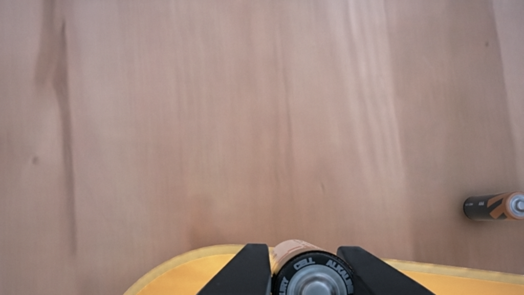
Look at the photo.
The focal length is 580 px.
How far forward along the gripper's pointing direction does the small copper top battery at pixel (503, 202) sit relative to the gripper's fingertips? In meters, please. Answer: 0.092 m.
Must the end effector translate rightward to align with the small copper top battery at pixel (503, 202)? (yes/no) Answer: Yes.
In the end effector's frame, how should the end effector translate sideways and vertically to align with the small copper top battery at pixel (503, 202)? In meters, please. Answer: Right by 0.076 m, then down by 0.024 m.
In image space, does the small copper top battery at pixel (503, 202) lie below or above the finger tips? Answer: Above.
